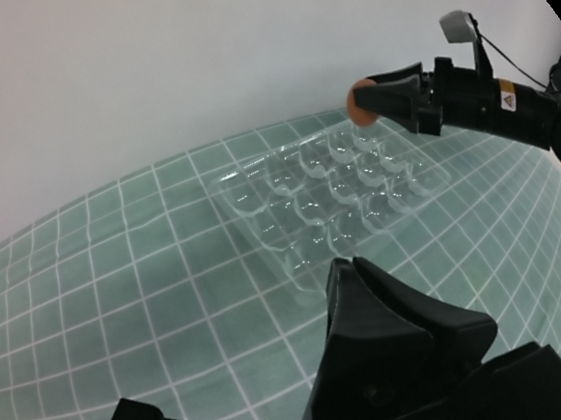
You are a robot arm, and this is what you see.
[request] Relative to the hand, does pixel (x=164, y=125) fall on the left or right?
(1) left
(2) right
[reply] (1)
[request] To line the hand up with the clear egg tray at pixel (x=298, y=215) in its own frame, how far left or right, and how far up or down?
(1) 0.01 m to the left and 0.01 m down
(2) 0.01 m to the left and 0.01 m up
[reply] (1)
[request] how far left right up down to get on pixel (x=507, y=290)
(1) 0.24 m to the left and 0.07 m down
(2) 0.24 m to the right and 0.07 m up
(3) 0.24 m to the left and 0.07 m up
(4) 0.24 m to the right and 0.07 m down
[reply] (4)
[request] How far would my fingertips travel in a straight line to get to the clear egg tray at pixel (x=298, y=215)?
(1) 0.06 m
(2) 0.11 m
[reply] (2)
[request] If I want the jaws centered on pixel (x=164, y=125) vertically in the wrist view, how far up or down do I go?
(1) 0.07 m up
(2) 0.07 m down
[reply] (1)
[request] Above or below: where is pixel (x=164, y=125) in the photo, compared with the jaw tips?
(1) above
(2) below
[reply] (1)
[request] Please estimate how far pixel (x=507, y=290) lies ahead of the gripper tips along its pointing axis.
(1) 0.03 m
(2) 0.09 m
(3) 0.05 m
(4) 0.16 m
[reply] (3)
